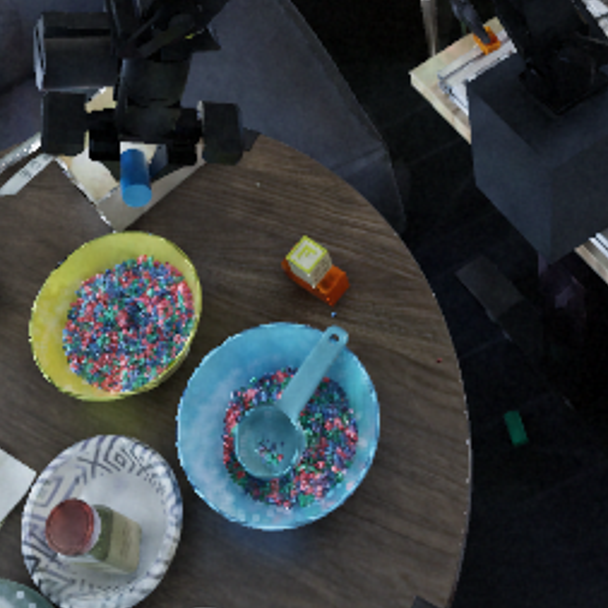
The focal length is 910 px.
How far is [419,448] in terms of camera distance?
2.713 ft

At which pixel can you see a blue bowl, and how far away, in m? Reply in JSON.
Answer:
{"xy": [282, 349], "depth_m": 0.844}

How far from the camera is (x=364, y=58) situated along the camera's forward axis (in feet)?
7.543

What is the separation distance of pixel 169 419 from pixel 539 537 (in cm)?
108.6

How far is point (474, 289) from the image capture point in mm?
1904

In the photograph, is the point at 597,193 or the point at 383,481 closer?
the point at 383,481

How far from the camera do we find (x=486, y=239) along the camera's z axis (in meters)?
2.028

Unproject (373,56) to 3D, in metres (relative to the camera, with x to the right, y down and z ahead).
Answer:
(0.180, -0.635, 2.296)

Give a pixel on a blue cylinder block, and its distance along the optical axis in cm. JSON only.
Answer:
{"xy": [135, 171], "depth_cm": 86.3}

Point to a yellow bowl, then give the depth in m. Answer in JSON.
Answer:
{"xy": [49, 337], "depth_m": 0.892}

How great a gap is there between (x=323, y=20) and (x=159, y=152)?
1.656 m

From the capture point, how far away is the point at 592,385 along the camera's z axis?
1669 millimetres

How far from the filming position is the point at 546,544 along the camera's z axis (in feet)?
5.786

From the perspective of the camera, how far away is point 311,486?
2.670ft

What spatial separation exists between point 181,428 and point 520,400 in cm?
119.3

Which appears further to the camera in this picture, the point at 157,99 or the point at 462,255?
the point at 462,255

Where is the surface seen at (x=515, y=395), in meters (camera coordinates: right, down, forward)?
(0.410, 0.172, 1.881)

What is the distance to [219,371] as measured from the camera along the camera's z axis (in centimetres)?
83.9

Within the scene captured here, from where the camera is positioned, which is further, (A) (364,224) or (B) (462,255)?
(B) (462,255)

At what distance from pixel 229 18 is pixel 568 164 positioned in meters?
1.229
